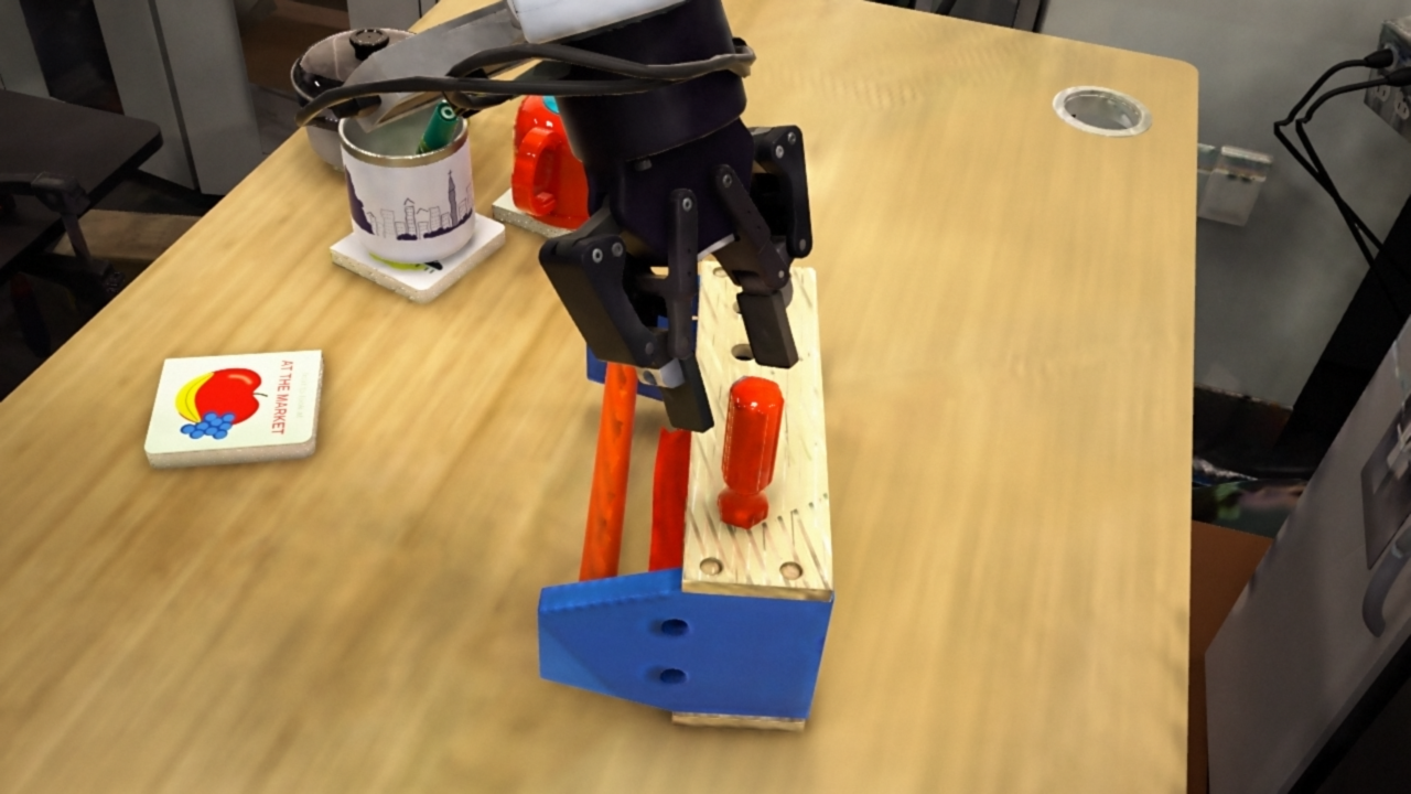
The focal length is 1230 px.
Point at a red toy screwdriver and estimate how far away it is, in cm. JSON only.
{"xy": [758, 436], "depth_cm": 54.9}
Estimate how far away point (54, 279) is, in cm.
106.7
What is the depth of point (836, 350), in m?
0.88
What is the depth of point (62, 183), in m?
1.00
